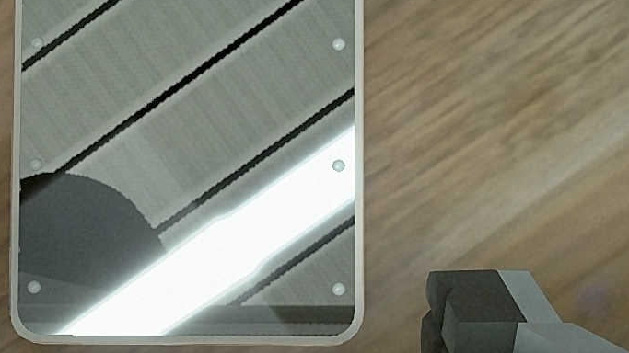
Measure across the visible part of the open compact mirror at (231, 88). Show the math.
True size ≈ 6.3 cm
Edge pixels: (12, 88), (363, 88)
Size in pixels = 363 − 12 = 351 px
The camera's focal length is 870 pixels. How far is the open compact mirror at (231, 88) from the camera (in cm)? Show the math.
Depth = focal length × true size ÷ size in pixels = 870 × 6.3 ÷ 351 = 15.6 cm
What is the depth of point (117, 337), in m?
0.153
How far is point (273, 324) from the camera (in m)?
0.153
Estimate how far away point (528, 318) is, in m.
0.121
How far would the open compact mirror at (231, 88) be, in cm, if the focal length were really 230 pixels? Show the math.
Depth = focal length × true size ÷ size in pixels = 230 × 6.3 ÷ 351 = 4.1 cm
